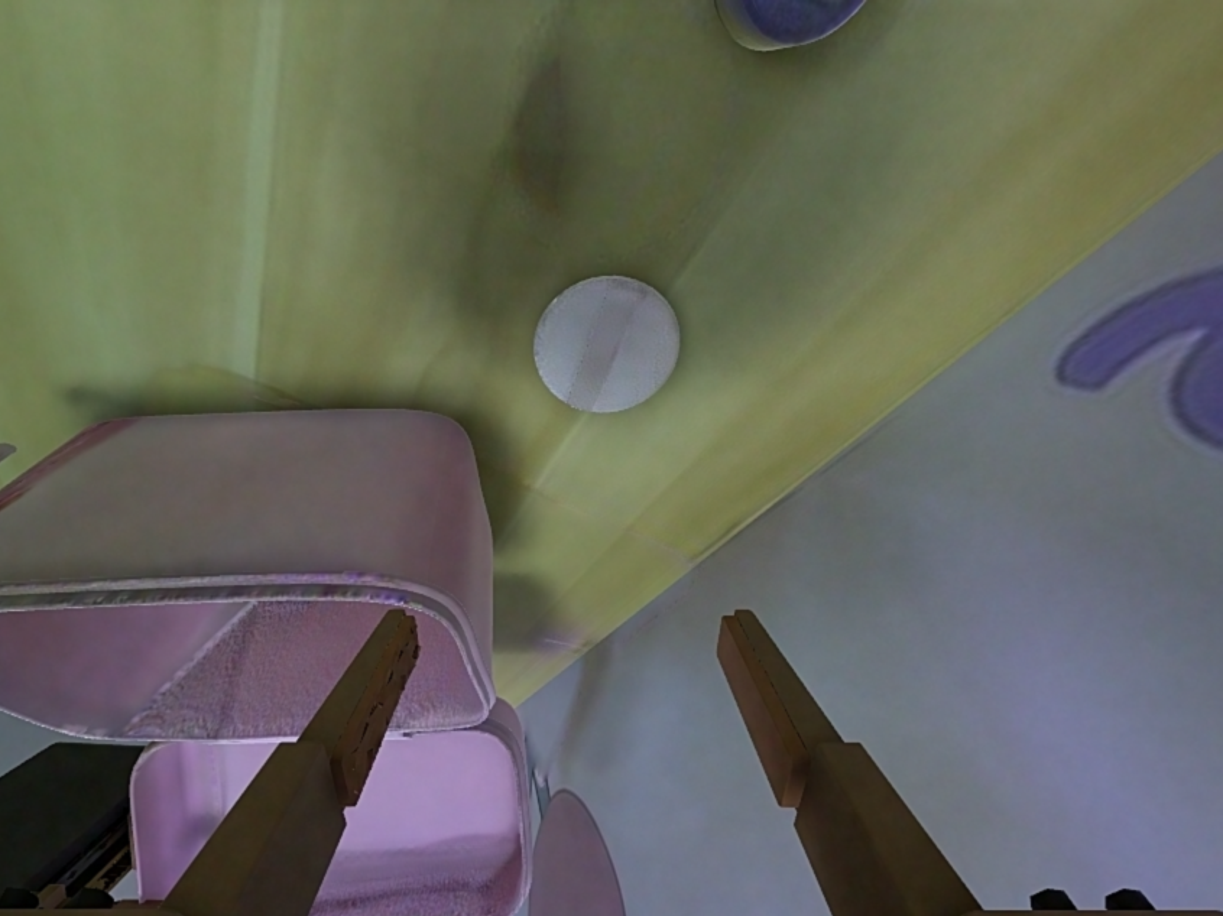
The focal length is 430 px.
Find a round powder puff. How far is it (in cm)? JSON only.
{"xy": [594, 369], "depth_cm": 17.0}
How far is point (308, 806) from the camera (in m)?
0.064
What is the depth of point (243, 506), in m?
0.144
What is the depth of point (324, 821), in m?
0.068
